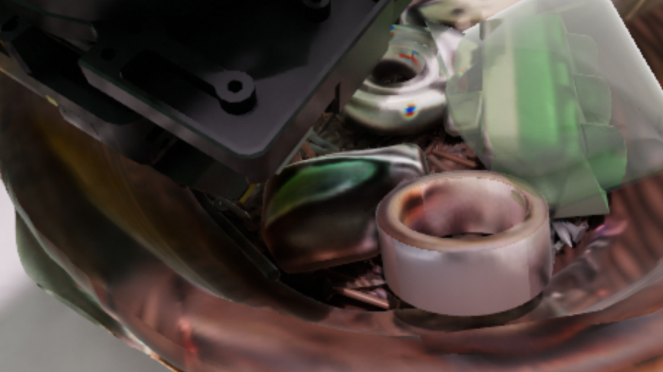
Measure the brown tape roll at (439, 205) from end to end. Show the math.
Actual size ≈ 4.0 cm
Edges: (381, 249), (550, 236)
Size in pixels = √((550 − 381)² + (249 − 236)²) = 169 px
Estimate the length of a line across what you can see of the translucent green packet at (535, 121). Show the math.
Actual size ≈ 5.5 cm
Edges: (476, 156), (644, 59)
Size in pixels = √((644 − 476)² + (156 − 59)²) = 194 px
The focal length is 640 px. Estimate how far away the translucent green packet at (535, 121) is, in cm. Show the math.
Depth = focal length × actual size ÷ size in pixels = 640 × 5.5 ÷ 194 = 18.1 cm
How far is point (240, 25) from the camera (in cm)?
11.3
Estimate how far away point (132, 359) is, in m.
0.181
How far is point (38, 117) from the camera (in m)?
0.158
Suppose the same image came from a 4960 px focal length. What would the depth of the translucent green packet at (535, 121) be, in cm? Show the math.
Depth = focal length × actual size ÷ size in pixels = 4960 × 5.5 ÷ 194 = 140.6 cm
